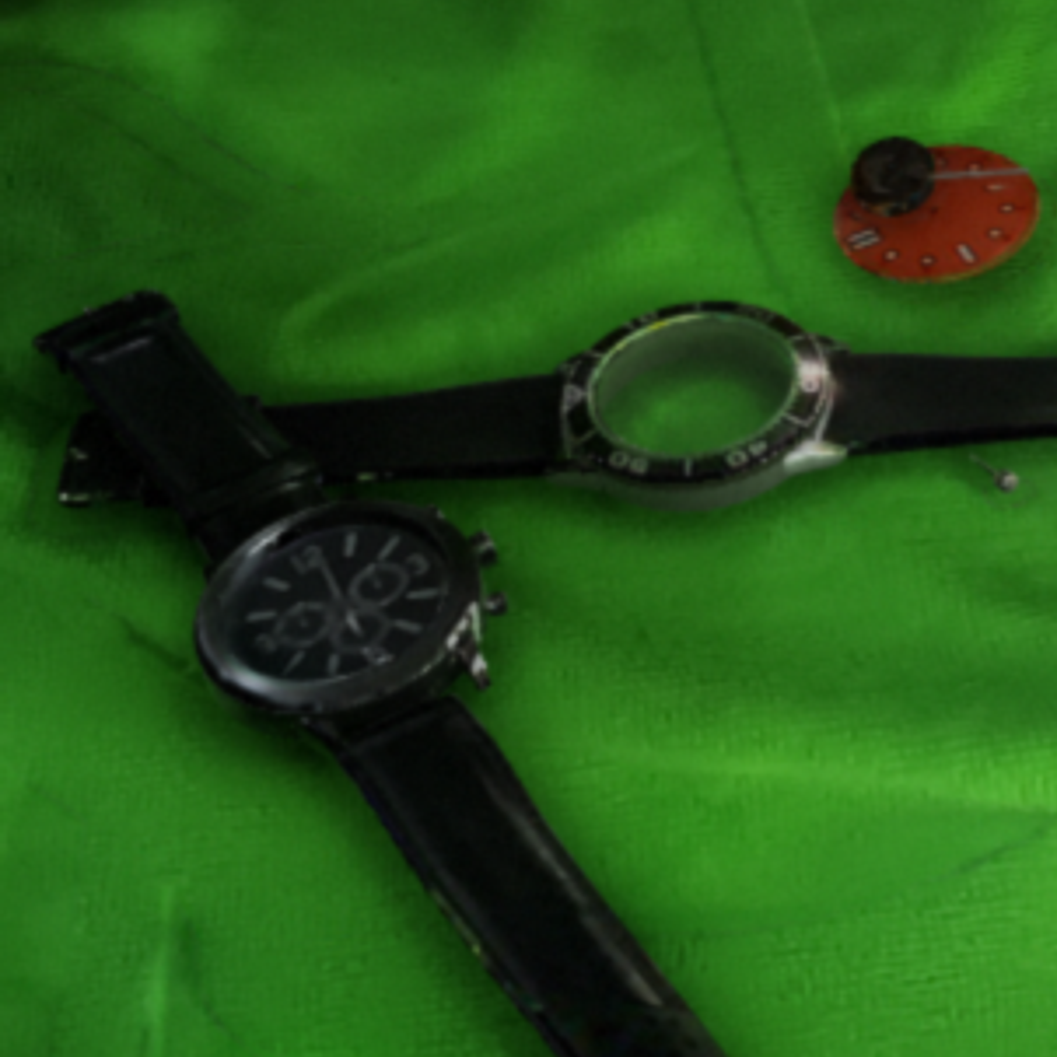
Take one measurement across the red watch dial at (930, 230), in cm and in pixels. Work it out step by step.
Real size ~ 3.3 cm
Endpoints: (837, 239), (1035, 222)
Size in the image = sqrt((1035 - 837)**2 + (239 - 222)**2) = 199 px
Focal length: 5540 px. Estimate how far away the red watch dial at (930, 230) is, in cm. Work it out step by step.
Distance = focal length * real size / size in the image = 5540 * 3.3 / 199 = 91.9 cm
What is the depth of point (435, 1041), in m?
0.787
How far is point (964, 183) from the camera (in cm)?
91.6
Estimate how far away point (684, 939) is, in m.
0.797
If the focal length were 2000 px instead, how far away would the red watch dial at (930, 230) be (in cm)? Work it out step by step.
Distance = focal length * real size / size in the image = 2000 * 3.3 / 199 = 33.2 cm
